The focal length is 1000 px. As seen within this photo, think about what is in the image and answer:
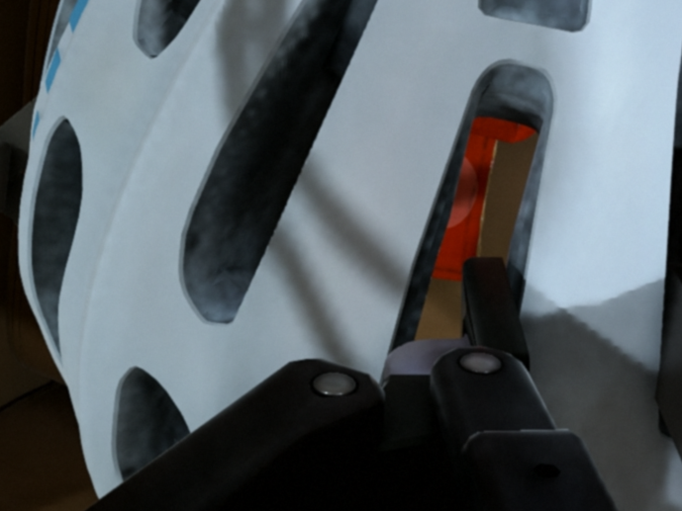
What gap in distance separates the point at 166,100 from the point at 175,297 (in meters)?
0.034

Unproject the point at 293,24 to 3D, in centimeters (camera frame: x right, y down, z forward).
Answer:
(-0.8, -3.7, 16.0)

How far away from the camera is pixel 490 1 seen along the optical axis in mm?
153

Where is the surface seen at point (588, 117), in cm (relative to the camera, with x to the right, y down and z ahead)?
(3.8, -2.1, 15.3)

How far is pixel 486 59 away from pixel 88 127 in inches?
3.07

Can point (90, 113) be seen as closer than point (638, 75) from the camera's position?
No

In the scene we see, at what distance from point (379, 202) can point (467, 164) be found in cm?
30.4

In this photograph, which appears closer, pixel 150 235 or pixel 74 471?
pixel 150 235

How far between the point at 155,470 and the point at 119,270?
8.6 cm

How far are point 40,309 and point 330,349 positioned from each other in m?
0.082

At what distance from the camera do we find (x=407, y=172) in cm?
15.9

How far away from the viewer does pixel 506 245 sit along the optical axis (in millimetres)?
514

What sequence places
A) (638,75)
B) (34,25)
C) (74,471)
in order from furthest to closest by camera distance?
(74,471), (34,25), (638,75)

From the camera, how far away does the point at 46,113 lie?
7.75 inches

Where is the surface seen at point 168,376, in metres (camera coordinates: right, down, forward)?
(-0.031, 0.022, 0.184)

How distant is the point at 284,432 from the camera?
0.108 metres

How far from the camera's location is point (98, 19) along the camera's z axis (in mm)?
186

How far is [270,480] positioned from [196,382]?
0.081m

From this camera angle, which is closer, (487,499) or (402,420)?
(487,499)

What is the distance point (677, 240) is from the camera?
0.173 metres

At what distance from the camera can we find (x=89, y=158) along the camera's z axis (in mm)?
189

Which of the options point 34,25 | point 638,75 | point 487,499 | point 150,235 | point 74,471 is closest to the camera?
point 487,499

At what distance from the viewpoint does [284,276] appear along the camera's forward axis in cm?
17.0
